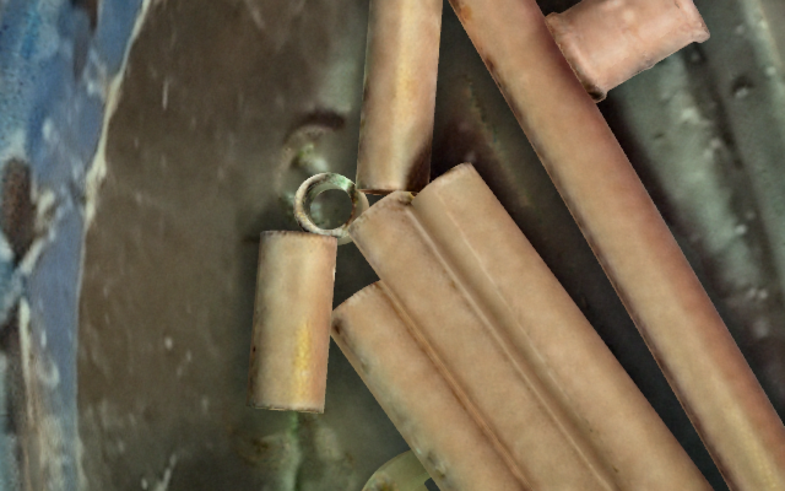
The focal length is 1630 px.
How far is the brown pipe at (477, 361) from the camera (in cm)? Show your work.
Real size ≈ 1.8 cm
Edge pixels: (452, 379), (510, 338)
Size in pixels = √((510 - 452)² + (379 - 338)²) = 71 px
Depth = focal length · real size / size in pixels = 1630 · 1.8 / 71 = 41.3 cm
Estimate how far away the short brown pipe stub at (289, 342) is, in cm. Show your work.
Real size ≈ 4.5 cm
Edge pixels: (284, 409), (299, 232)
Size in pixels = √((299 - 284)² + (409 - 232)²) = 178 px
Depth = focal length · real size / size in pixels = 1630 · 4.5 / 178 = 41.2 cm
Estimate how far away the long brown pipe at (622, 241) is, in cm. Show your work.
Real size ≈ 1.9 cm
Edge pixels: (596, 257), (663, 218)
Size in pixels = √((663 - 596)² + (257 - 218)²) = 78 px
Depth = focal length · real size / size in pixels = 1630 · 1.9 / 78 = 39.7 cm
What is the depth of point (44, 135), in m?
0.317
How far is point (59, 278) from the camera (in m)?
0.330
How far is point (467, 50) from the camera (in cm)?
43.7
